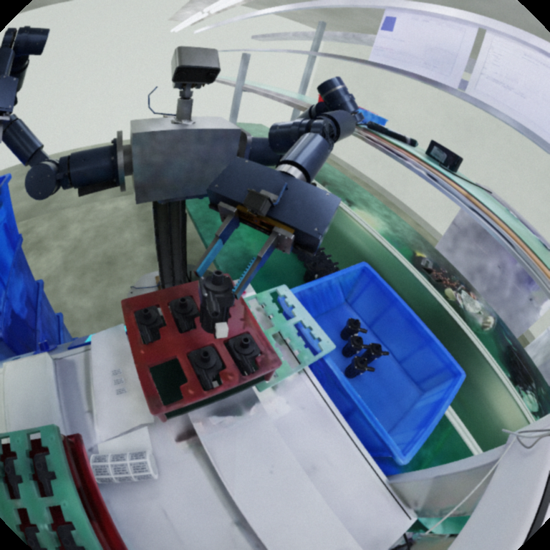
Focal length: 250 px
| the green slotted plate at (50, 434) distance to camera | 7 inches |
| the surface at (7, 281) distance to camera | 18 inches |
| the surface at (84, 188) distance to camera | 20 inches |
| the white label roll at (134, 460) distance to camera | 10 inches |
